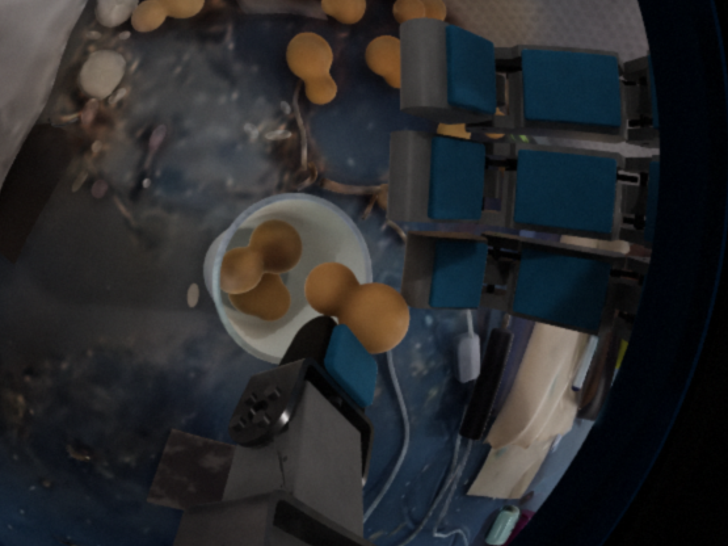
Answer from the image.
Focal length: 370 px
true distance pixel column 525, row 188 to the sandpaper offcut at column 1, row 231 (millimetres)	239
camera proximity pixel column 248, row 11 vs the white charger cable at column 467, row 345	pixel column 248, row 11
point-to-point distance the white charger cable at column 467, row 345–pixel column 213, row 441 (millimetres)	214
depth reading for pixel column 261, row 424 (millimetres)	73
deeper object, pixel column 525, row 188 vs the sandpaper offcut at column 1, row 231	sandpaper offcut at column 1, row 231
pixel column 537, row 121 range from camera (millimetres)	94
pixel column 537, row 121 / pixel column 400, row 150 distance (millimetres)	44
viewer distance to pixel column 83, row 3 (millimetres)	120
